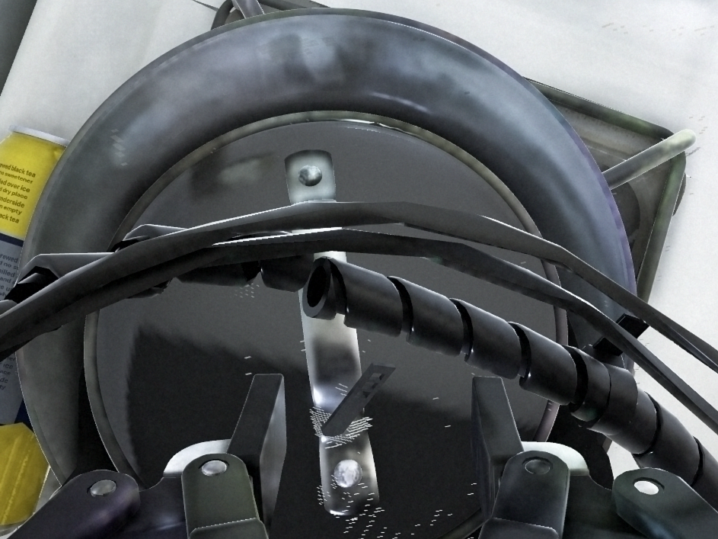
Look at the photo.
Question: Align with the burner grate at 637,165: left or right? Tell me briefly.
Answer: That's right.

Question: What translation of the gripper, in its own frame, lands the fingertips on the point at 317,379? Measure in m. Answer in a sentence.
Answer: It's 0.018 m left, 0.011 m down and 0.035 m forward in the gripper's frame.

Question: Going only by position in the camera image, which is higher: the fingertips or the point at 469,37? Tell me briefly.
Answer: The point at 469,37 is higher in the camera image.

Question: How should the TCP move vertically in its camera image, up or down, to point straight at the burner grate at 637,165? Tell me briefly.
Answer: Shift up.

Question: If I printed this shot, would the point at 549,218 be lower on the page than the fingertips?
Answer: No.

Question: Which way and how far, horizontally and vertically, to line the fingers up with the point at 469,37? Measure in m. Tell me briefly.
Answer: 0.038 m right and 0.074 m up.

